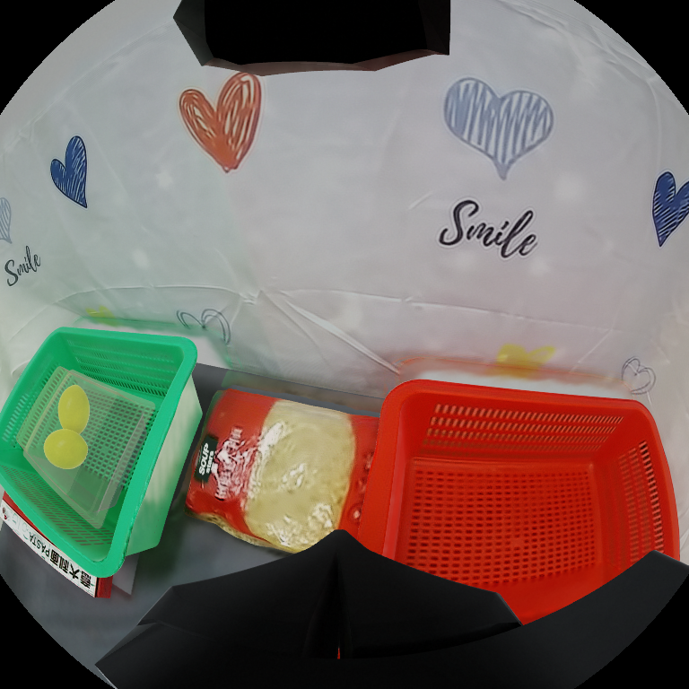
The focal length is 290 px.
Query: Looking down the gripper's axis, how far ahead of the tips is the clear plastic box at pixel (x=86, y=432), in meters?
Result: 0.122 meters
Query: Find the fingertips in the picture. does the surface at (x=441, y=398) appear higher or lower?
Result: Higher
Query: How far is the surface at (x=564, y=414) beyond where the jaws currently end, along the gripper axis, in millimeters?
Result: 132 millimeters
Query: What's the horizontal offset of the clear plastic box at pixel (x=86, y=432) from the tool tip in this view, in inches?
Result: 10.7 inches left
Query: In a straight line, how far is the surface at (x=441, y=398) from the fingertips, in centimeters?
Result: 17.2 centimeters
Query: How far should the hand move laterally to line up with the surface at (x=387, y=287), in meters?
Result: 0.039 meters right
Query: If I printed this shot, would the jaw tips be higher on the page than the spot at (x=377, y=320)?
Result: No
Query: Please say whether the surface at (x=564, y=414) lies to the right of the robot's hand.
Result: Yes
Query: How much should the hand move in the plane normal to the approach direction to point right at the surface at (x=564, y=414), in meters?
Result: 0.219 meters right / 0.017 meters up
